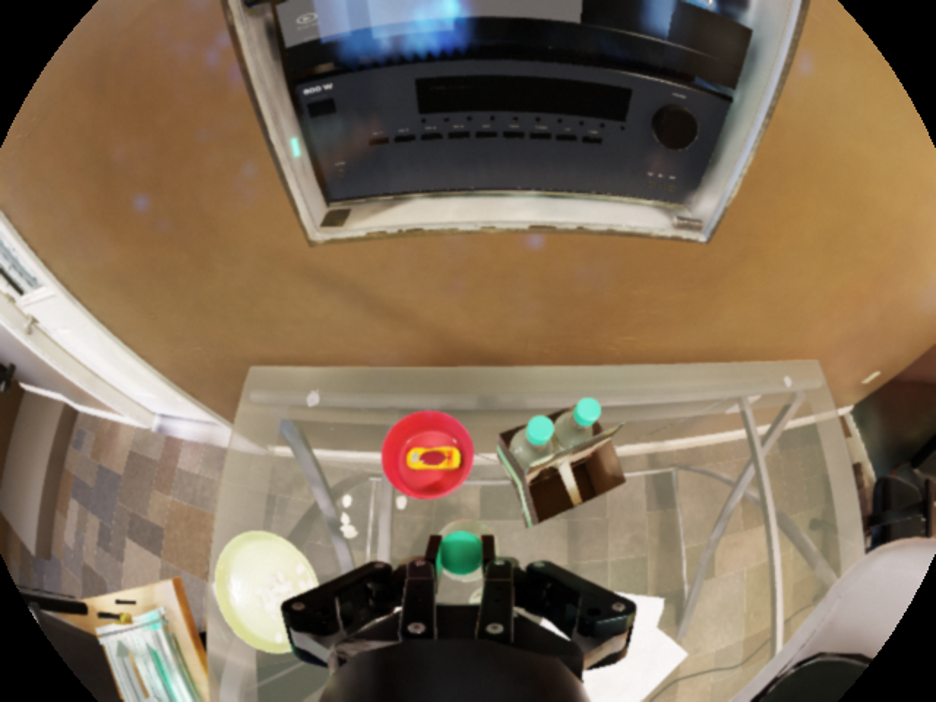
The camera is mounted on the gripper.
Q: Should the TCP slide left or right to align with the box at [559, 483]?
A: Right
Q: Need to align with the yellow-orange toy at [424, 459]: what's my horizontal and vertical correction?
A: Left: 5.5 cm, up: 0.5 cm
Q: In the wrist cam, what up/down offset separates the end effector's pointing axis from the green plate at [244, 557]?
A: Down: 16.5 cm
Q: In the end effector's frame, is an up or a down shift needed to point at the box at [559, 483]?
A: Down
